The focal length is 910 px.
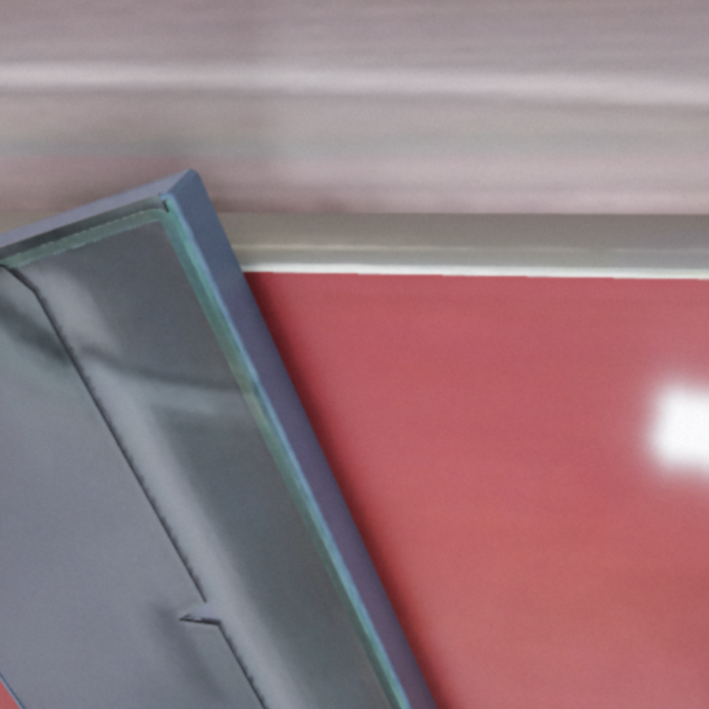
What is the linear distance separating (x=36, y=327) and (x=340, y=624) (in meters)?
0.084

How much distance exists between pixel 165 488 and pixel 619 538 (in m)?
0.089

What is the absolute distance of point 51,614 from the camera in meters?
0.195

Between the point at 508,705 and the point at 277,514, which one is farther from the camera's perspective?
the point at 508,705

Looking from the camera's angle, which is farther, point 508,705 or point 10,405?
point 508,705

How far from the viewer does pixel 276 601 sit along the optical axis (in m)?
0.185

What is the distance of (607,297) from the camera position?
0.156 meters

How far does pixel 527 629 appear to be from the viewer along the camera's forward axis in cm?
19.6

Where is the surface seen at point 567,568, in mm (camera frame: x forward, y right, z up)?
(186, 43, -43)

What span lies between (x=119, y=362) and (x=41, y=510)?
41mm

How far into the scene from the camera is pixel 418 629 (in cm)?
20.1

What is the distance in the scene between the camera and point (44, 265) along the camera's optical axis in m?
0.154

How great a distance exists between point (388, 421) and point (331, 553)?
0.028 m

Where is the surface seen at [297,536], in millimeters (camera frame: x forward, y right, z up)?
(175, -11, -35)

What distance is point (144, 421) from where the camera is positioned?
0.167 metres

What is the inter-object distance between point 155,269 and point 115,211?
12 millimetres

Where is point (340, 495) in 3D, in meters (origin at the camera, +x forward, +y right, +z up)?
(0.184, -0.003, -0.028)

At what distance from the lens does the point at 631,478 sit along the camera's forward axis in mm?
173

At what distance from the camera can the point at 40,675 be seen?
0.206 m

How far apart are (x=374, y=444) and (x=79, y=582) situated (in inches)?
2.71

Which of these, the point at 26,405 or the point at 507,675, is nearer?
the point at 26,405

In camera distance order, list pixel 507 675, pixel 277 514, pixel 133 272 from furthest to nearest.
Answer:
pixel 507 675 > pixel 277 514 > pixel 133 272

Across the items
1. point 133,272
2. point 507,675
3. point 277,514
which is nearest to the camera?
point 133,272
